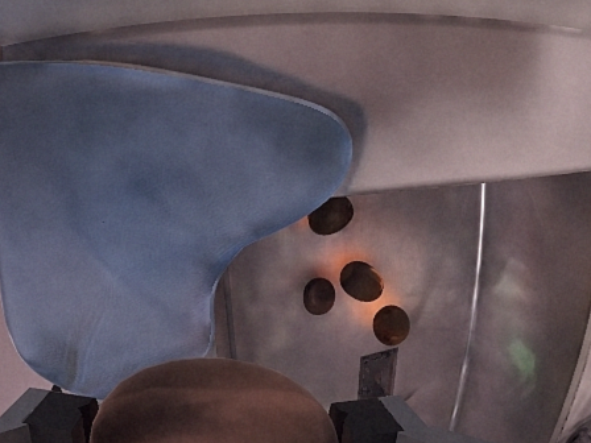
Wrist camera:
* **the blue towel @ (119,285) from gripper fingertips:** 16.2 centimeters.
